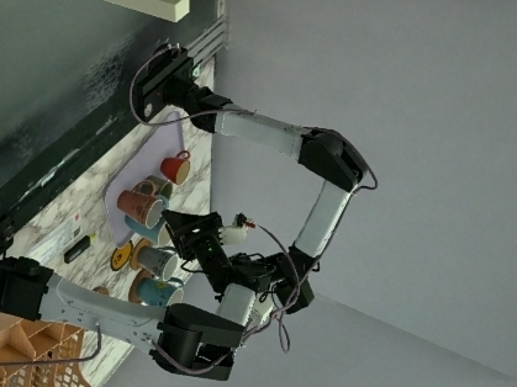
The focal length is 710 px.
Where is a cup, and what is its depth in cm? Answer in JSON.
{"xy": [130, 205], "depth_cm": 156.2}
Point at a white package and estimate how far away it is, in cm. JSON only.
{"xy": [74, 229], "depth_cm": 146.7}
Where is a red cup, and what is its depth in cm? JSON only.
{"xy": [177, 167], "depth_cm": 168.4}
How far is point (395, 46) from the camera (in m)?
1.563
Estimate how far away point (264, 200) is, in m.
2.033
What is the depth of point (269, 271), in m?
1.343
